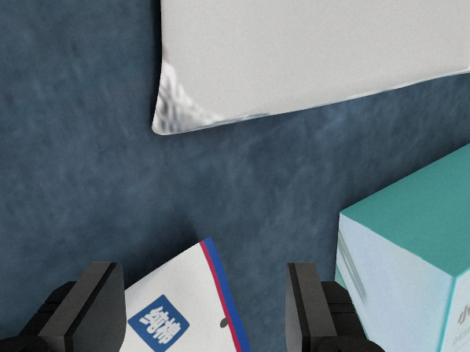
<question>After going 200 mm forward, am I still short of the point at (0,233)?</question>
<answer>no</answer>
<question>Am I to the right of the point at (408,75), meaning I should slide left?</question>
<answer>no</answer>
<question>Quick one: lateral offset from the jaws to the point at (0,233)?</question>
<answer>left: 94 mm</answer>
<question>What is the projected distance from the fingertips to the point at (408,75) along the approach direction?</question>
<answer>206 mm</answer>
<question>Please tell me the depth of the point at (220,140) as seen from the camera.</question>
<answer>282 mm</answer>
